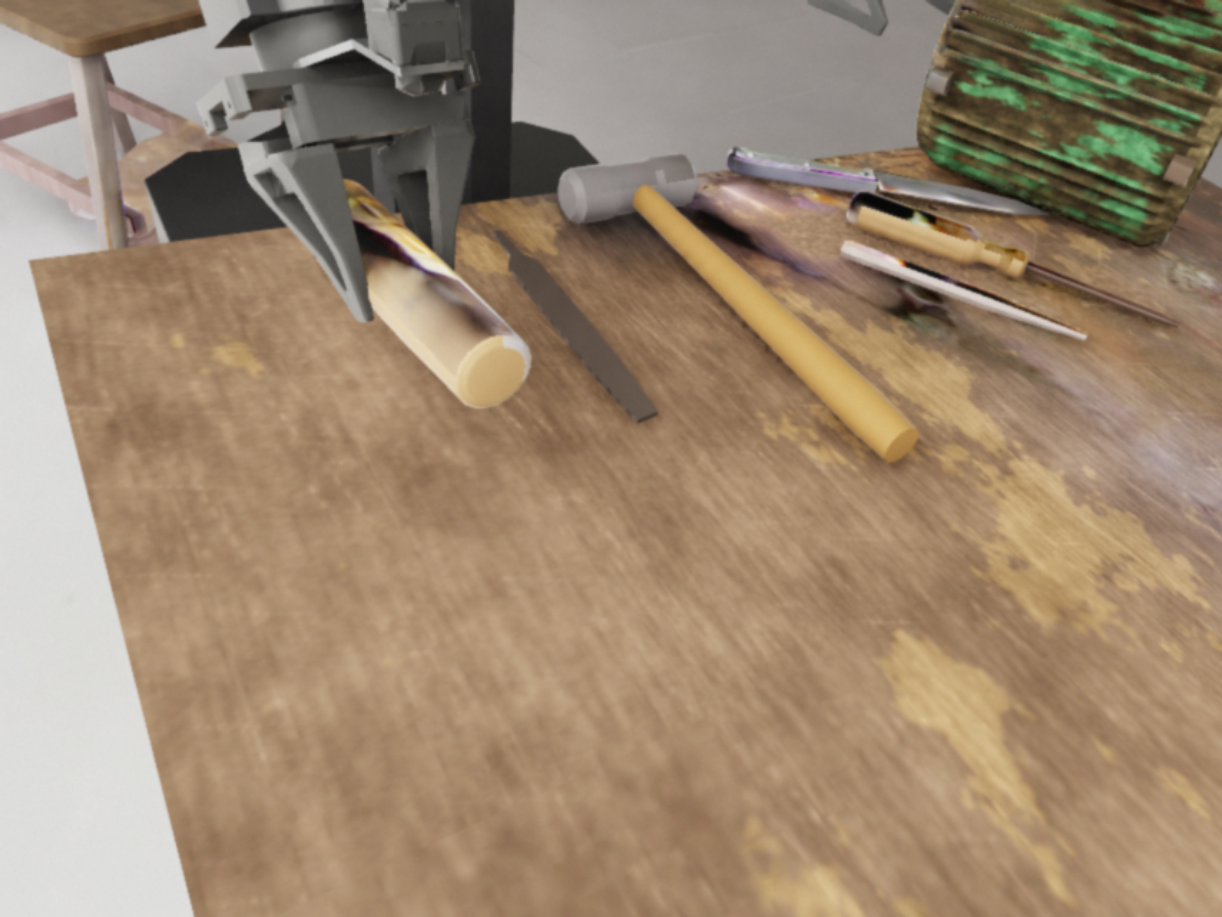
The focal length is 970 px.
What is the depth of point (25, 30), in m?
1.11
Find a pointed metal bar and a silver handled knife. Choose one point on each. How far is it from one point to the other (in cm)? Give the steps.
Pointed metal bar: at (1022, 314), depth ≈ 65.4 cm
Silver handled knife: at (817, 172), depth ≈ 74.7 cm
Offset across the image ≈ 17.9 cm
Depth offset = 74.7 − 65.4 = 9.3 cm
Total distance = √(offset across the image² + depth offset²) = √(17.9² + 9.3²) = 20.2 cm
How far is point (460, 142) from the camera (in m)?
0.42
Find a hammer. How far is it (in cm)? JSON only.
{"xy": [820, 371], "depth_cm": 53.8}
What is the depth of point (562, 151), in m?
1.50
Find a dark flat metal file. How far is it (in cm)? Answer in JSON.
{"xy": [536, 290], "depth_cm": 58.3}
